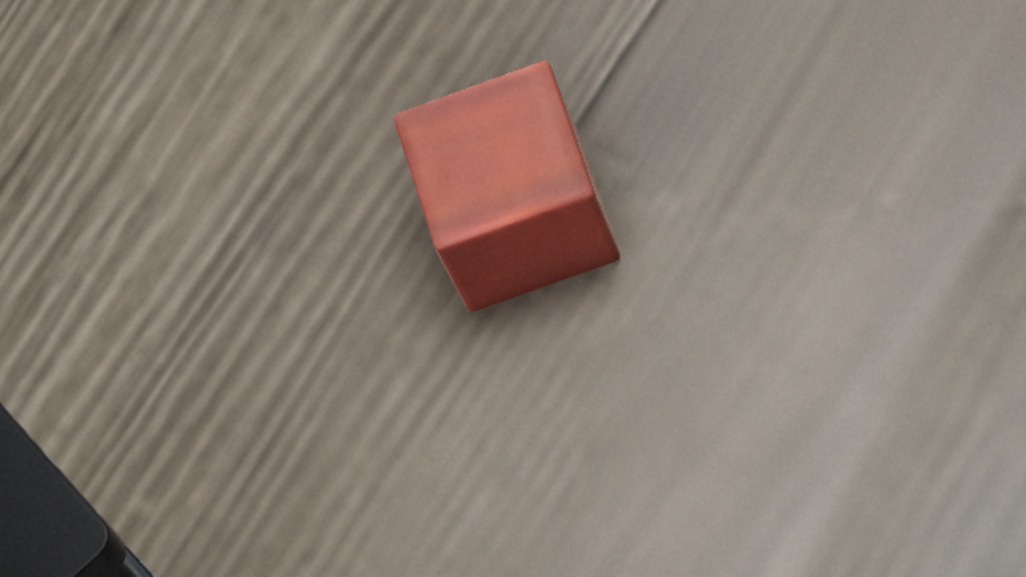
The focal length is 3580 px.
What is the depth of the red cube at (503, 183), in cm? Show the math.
Real size: about 4.0 cm
Edge pixels: (469, 87), (541, 288)
Apparent size = sqrt((541 - 469)^2 + (288 - 87)^2) = 214 px
Depth = focal length * real size / apparent size = 3580 * 4.0 / 214 = 66.9 cm
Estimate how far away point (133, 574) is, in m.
0.40
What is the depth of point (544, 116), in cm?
63.2
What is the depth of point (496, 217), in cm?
62.6
